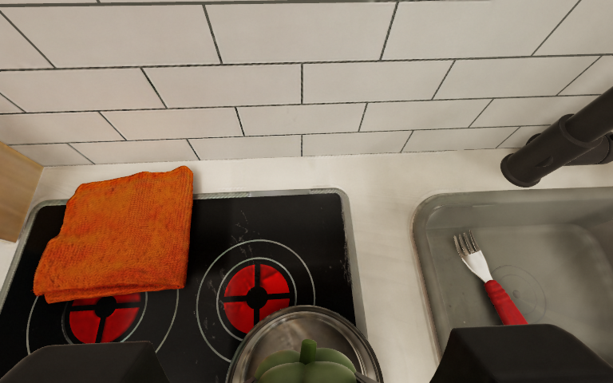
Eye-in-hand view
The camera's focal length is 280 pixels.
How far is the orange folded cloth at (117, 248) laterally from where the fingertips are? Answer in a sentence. Laterally, the orange folded cloth at (117, 248) lies away from the gripper tips by 0.145 m left.
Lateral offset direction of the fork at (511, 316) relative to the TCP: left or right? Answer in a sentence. Relative to my fingers, the fork at (511, 316) is on my right.
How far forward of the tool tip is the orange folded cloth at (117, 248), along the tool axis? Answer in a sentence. The orange folded cloth at (117, 248) lies ahead of the gripper tips, along the gripper axis, by 0.096 m.
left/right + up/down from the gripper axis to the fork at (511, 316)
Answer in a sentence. The sideways and vertical offset from the gripper's axis to the fork at (511, 316) is 0.200 m right and 0.059 m down.
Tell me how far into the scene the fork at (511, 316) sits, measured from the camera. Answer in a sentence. From the viewpoint of this photo, the fork at (511, 316) is 0.264 m away.
